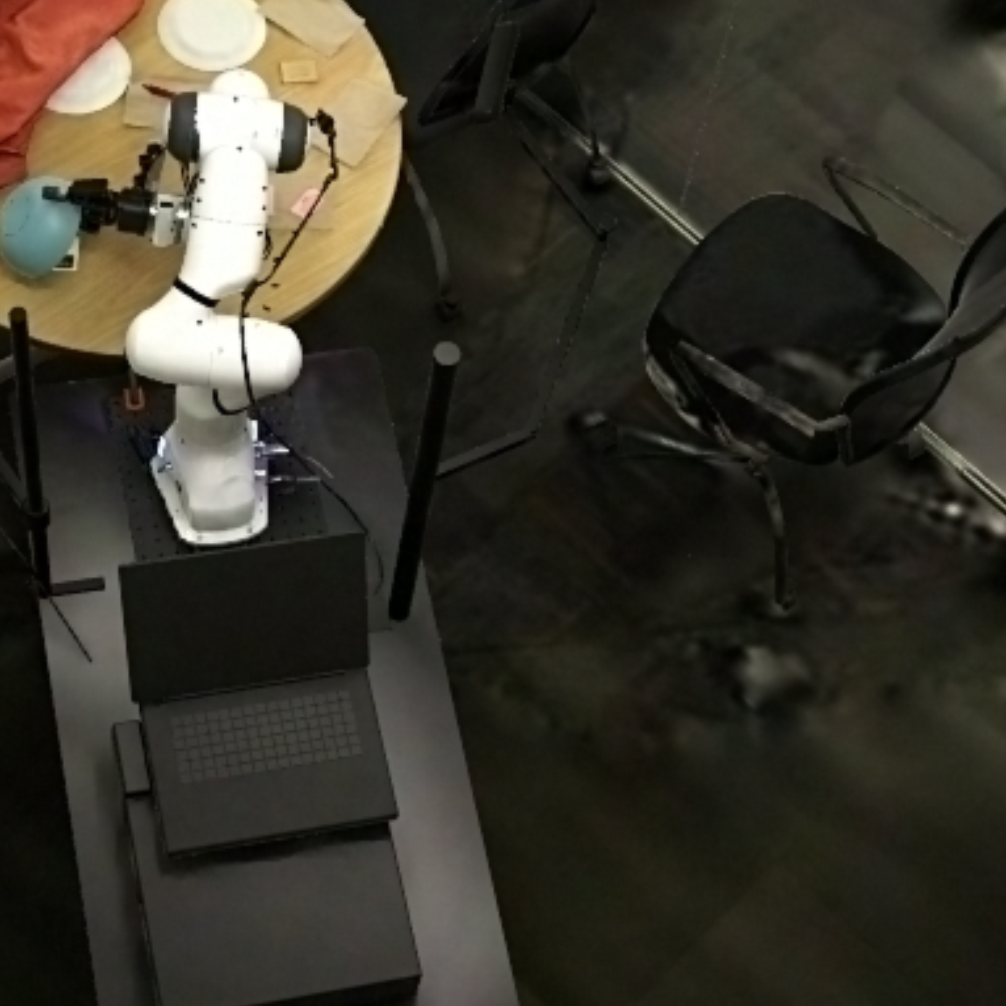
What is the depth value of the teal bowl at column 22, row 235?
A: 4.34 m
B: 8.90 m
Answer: A
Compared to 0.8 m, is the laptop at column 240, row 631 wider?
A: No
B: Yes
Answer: A
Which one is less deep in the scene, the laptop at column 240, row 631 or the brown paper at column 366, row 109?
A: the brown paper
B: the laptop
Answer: B
